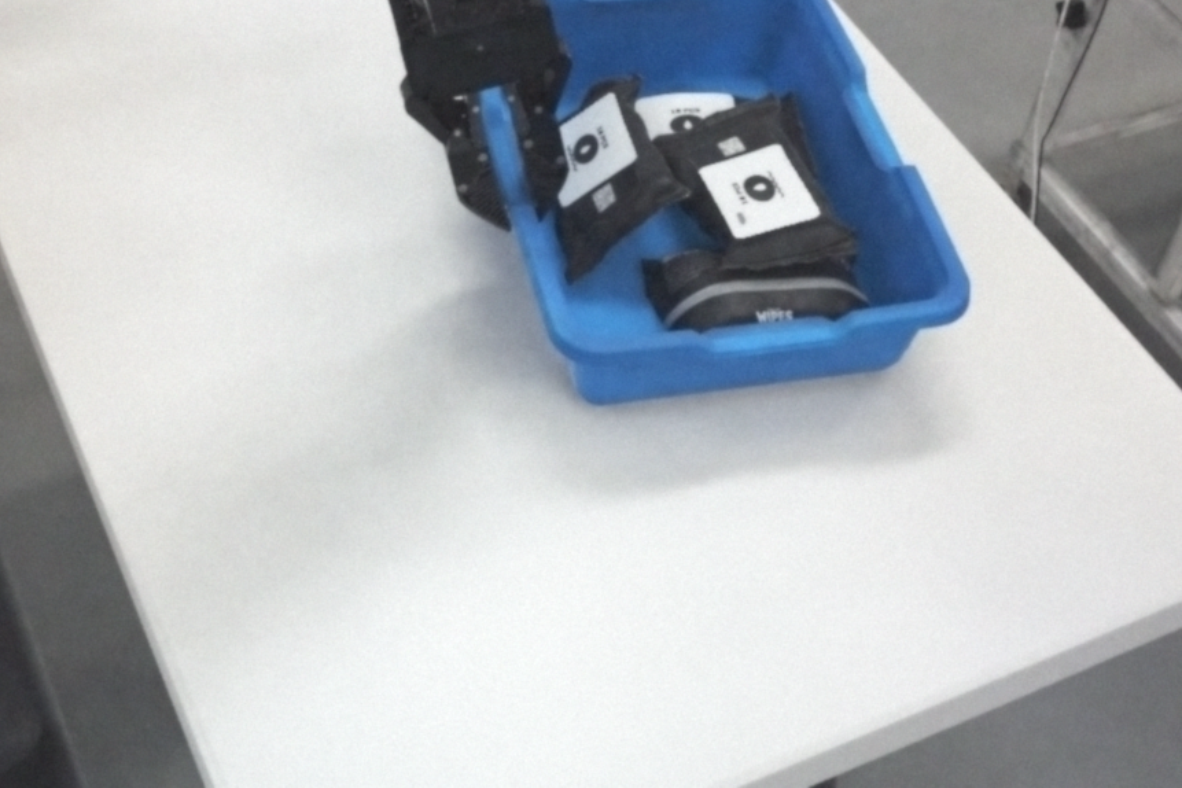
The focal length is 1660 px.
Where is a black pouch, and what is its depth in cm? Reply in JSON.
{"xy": [750, 210], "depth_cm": 96.8}
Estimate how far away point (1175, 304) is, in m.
1.945
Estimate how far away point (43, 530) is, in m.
1.764
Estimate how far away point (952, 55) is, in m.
2.396
